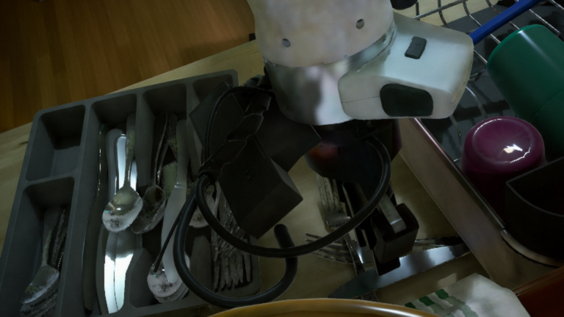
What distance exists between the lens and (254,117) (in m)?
0.357

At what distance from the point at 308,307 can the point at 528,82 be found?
363 mm

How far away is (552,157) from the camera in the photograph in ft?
1.563

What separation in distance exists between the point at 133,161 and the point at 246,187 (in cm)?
36.1

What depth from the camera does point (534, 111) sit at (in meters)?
0.490

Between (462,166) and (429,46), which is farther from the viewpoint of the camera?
(462,166)

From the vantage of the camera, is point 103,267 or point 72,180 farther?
point 72,180

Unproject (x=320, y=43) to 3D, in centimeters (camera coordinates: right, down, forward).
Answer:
(2.2, -6.5, 33.2)

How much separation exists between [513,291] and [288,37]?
0.208 metres

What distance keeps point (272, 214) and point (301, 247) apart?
0.042m

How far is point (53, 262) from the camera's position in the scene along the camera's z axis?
58.6 cm

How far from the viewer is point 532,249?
0.403 meters

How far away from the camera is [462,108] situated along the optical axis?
2.112 feet

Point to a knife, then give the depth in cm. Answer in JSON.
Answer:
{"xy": [107, 268], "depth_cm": 58.8}

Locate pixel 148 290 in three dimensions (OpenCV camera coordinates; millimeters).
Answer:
(-130, 129, 571)

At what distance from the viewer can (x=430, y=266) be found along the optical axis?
0.532 meters

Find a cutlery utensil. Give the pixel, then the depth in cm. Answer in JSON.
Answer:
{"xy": [247, 262], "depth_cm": 56.3}

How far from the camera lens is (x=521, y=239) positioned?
407 mm

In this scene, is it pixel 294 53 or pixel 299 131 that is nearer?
pixel 294 53

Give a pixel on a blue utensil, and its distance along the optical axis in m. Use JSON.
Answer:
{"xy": [524, 6], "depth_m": 0.602}
